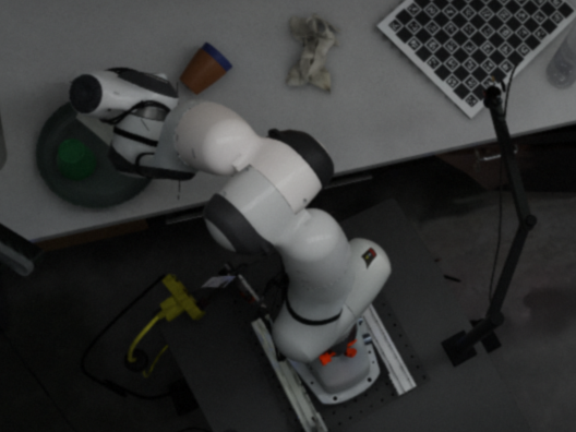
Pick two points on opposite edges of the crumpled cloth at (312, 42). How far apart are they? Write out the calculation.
Physical size ≈ 15.6 cm
Opposite edges: (305, 83), (317, 15)
Size in pixels = √((317 − 305)² + (83 − 15)²) = 69 px
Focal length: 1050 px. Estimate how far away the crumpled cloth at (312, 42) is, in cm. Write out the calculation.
Depth = focal length × physical size ÷ size in pixels = 1050 × 15.6 ÷ 69 = 237.4 cm
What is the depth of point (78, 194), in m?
2.136
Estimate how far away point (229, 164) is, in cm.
158.6
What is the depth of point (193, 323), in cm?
218.1
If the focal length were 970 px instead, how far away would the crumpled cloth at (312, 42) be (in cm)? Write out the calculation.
Depth = focal length × physical size ÷ size in pixels = 970 × 15.6 ÷ 69 = 219.3 cm
